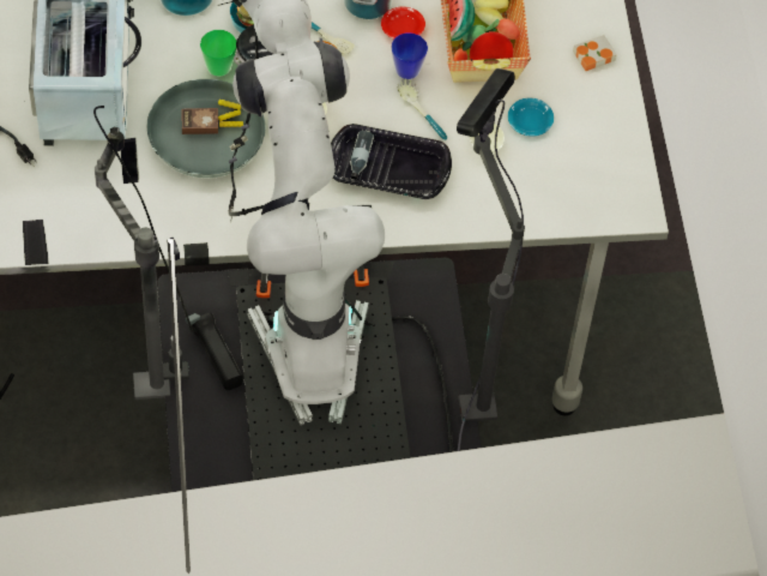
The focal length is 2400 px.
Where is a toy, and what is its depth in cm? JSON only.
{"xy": [461, 15], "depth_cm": 510.9}
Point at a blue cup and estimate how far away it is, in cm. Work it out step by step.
Position in the image: (415, 52)
Endpoints: (400, 76), (414, 33)
Size in the image = √((414 − 400)² + (76 − 33)²) = 45 px
True size ≈ 9.5 cm
Distance = focal length × true size ÷ size in the image = 2400 × 9.5 ÷ 45 = 506.7 cm
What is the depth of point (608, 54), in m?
5.173
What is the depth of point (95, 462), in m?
5.490
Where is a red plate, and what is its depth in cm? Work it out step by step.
Position in the image: (406, 16)
Endpoints: (381, 25), (424, 17)
Size in the image = √((424 − 381)² + (25 − 17)²) = 44 px
True size ≈ 9.6 cm
Distance = focal length × true size ÷ size in the image = 2400 × 9.6 ÷ 44 = 523.6 cm
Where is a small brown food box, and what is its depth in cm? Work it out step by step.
Position in the image: (201, 118)
Endpoints: (182, 121), (217, 121)
Size in the image = 217 − 182 = 35 px
True size ≈ 7.4 cm
Distance = focal length × true size ÷ size in the image = 2400 × 7.4 ÷ 35 = 507.4 cm
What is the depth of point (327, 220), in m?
4.388
